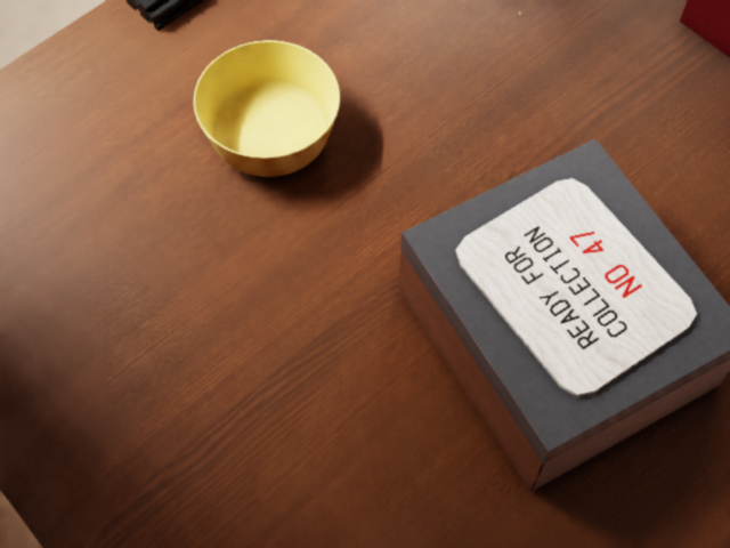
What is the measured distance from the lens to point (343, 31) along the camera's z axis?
1022 mm

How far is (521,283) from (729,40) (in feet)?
1.17

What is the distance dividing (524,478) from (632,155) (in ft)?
1.00

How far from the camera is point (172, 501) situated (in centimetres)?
81.3

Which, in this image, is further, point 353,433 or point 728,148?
point 728,148

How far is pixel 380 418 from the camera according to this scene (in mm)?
845

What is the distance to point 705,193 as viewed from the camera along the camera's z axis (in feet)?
3.10

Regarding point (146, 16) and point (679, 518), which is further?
point (146, 16)

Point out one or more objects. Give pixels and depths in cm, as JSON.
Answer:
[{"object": "yellow bowl", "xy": [245, 110], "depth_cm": 97.5}, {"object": "square block", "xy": [694, 362], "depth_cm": 77.5}, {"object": "white label", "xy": [554, 246], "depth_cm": 81.3}]

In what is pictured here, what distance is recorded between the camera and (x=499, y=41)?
1.02 m

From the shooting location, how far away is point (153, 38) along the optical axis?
3.333 feet

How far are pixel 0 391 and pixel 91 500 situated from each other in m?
0.11

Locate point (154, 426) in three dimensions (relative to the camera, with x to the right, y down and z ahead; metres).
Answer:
(-0.155, 0.112, 0.840)

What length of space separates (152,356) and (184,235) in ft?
0.35

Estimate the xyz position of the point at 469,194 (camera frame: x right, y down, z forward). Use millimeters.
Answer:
(86, -65, 940)

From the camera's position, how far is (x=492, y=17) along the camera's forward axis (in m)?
1.03

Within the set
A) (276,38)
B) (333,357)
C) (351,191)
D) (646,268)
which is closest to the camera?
(646,268)

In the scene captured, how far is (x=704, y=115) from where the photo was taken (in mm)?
982
